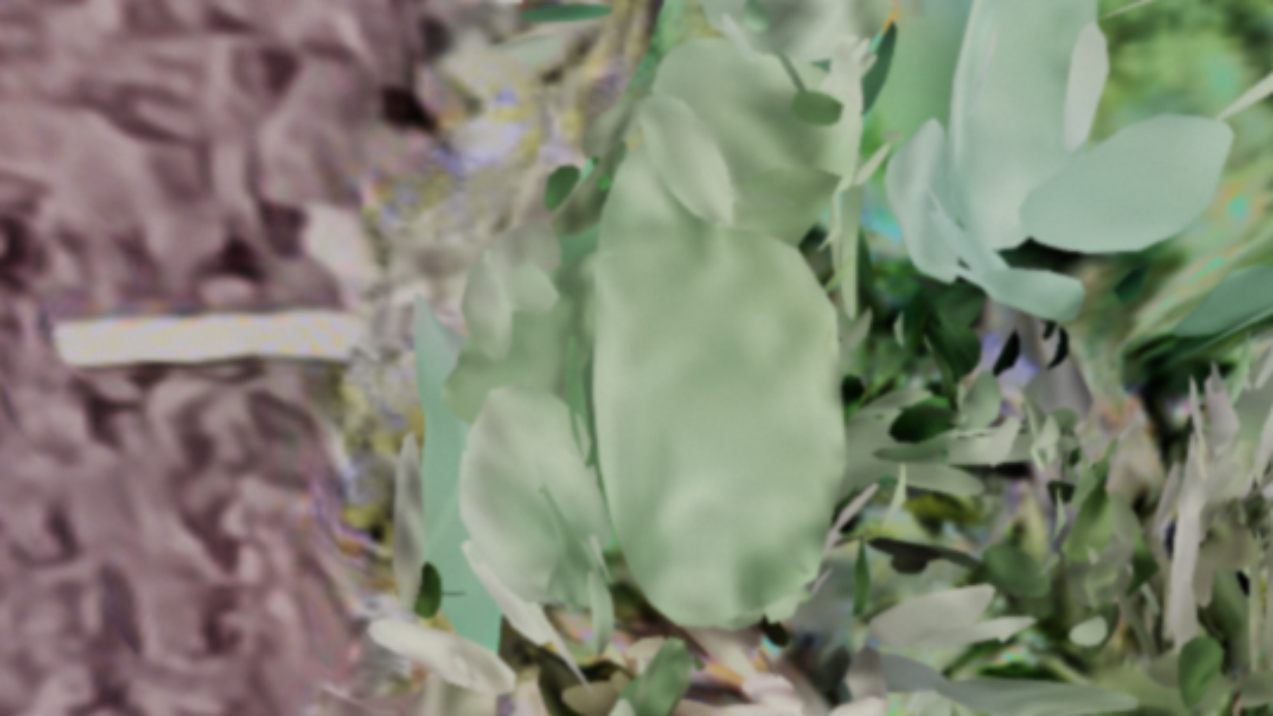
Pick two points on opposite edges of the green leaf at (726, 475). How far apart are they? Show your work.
True size ≈ 8.6 cm
Edges: (723, 628), (732, 228)
Size in the image = √((732 - 723)² + (628 - 228)²) = 400 px
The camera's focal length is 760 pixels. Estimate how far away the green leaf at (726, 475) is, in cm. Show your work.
Distance from the camera = focal length × true size / size in the image = 760 × 8.6 / 400 = 16.3 cm
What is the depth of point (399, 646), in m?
0.187
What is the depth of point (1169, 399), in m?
0.218
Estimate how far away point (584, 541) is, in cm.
16.1
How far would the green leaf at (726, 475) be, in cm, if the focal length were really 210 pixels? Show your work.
Distance from the camera = focal length × true size / size in the image = 210 × 8.6 / 400 = 4.5 cm
